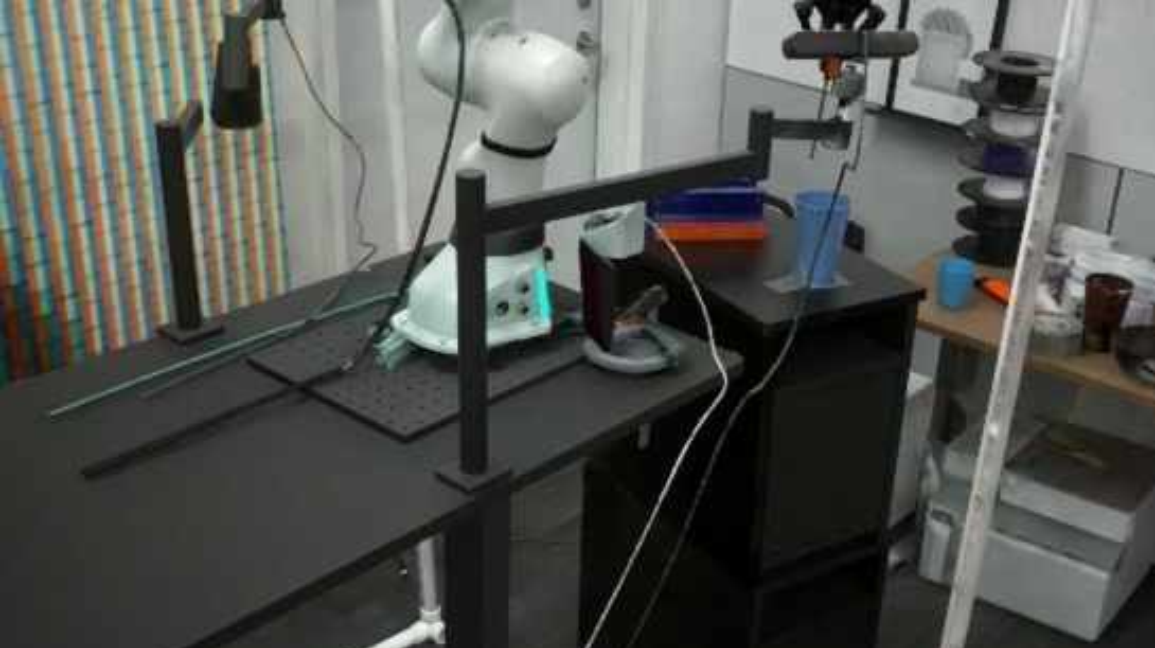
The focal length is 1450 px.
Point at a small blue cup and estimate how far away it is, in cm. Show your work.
Pixel: (948, 284)
Opposite edges: (956, 258), (956, 311)
Size in the image = 311 − 258 = 53 px
Actual size ≈ 11.1 cm
Depth = focal length × actual size / size in the image = 1450 × 11.1 / 53 = 303.7 cm
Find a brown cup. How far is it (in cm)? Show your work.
Pixel: (1098, 316)
Opposite edges: (1103, 353), (1111, 273)
Size in the image = √((1111 − 1103)² + (353 − 273)²) = 80 px
Actual size ≈ 15.1 cm
Depth = focal length × actual size / size in the image = 1450 × 15.1 / 80 = 273.7 cm
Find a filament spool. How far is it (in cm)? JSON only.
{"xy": [982, 212], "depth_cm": 308.9}
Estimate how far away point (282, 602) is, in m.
1.45
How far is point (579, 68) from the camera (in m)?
1.76
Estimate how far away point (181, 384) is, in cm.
182.9
